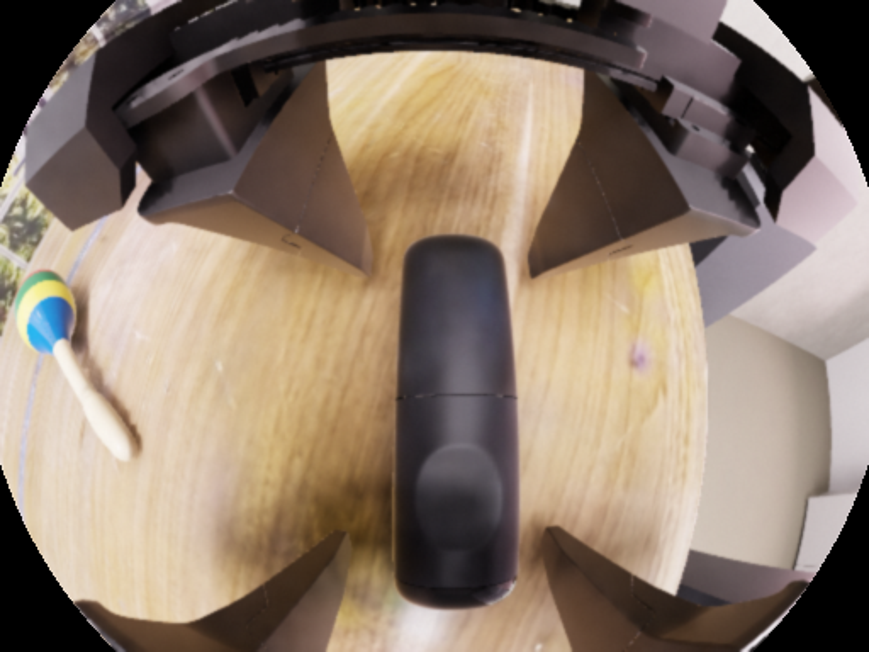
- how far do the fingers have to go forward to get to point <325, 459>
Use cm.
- 2.3 cm.
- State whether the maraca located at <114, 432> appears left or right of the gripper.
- Left.
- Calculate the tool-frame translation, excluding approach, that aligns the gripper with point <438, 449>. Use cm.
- 0.3 cm to the left and 3.2 cm up.
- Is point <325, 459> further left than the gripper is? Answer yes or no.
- Yes.
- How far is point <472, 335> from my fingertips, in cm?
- 6.8 cm.
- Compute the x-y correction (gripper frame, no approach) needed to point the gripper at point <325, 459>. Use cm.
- 4.4 cm to the left and 1.8 cm up.
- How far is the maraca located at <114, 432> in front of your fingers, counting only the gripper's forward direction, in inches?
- 0.3 in.
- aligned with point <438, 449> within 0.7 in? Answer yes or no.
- No.
